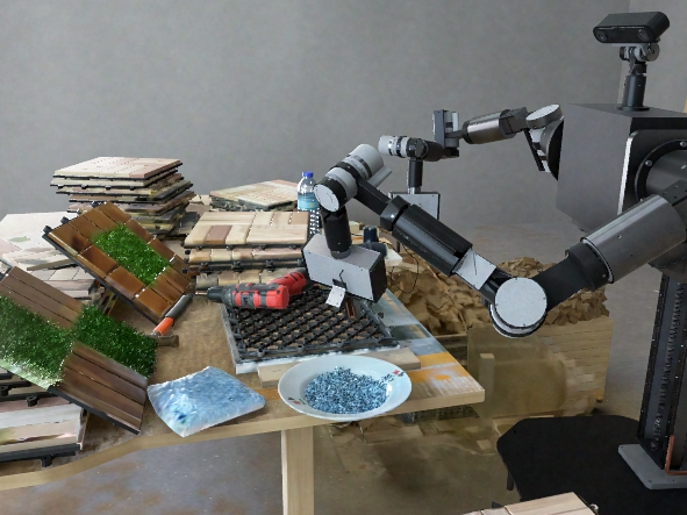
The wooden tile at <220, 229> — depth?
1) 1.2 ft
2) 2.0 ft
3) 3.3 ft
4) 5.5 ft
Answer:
4
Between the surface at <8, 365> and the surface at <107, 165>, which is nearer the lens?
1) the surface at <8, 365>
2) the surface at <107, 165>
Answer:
1
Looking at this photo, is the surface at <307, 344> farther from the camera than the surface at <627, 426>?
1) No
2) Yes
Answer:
1
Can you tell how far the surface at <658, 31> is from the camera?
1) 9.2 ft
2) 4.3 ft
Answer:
2
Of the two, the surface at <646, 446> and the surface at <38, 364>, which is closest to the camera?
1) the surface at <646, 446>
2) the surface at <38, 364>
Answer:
2
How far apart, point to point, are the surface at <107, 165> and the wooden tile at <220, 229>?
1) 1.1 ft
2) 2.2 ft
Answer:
2
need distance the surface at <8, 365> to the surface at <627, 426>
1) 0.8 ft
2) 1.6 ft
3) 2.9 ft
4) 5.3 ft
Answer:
4
